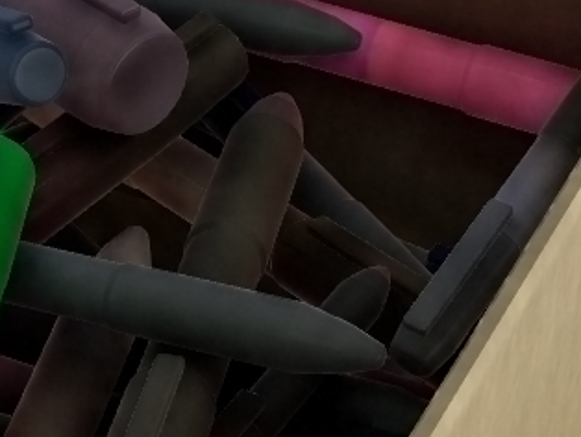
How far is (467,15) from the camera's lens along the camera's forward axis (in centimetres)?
34.1

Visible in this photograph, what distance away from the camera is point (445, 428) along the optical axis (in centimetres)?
19.5

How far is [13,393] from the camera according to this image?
294 millimetres

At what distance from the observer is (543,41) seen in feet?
1.110

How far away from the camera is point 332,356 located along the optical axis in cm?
26.3

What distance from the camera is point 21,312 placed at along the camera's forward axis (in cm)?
30.4

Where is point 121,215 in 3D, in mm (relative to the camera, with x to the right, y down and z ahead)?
(-25, 0, 378)

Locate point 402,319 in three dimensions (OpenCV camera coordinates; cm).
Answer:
(1.3, 1.2, 29.7)

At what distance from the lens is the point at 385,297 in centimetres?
29.5

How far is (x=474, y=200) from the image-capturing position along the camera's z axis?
1.172 ft

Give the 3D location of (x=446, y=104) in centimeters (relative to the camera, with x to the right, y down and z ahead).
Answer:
(2.1, -1.5, 33.6)

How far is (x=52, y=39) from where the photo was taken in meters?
0.307
